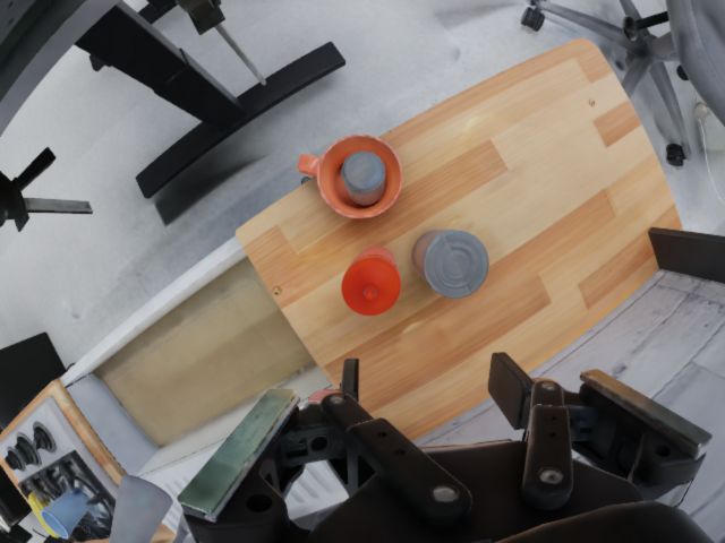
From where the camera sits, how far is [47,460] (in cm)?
30.8

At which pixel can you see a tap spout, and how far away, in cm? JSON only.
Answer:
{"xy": [141, 510], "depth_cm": 15.0}

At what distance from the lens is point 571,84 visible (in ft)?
0.836

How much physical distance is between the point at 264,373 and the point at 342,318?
0.166m

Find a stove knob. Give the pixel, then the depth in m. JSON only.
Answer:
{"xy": [23, 451], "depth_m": 0.293}

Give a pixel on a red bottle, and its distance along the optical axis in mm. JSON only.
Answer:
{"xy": [381, 286], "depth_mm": 185}

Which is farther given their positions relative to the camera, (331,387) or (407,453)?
(331,387)

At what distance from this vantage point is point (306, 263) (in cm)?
28.0

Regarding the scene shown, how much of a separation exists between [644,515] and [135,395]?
1.696ft

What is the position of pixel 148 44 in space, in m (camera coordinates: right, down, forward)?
(-0.287, -0.305, 0.342)

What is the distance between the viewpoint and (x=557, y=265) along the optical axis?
27.8cm

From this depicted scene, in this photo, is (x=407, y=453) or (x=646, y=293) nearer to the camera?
(x=407, y=453)

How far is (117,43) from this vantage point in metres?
0.299

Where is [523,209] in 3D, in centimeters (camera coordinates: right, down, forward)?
(13.6, -5.2, 27.2)

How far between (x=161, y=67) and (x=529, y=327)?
0.584 m

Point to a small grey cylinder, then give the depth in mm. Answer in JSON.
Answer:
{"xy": [359, 180], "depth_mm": 212}

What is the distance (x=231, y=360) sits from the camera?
384 mm

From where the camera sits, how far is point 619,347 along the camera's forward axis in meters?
0.234

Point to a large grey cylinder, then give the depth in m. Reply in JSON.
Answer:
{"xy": [444, 264], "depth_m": 0.217}

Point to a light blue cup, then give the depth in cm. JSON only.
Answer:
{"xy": [66, 513], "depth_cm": 25.5}

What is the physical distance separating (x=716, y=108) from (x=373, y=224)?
0.605m

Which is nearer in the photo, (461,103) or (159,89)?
(461,103)

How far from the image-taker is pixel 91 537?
1.035 ft
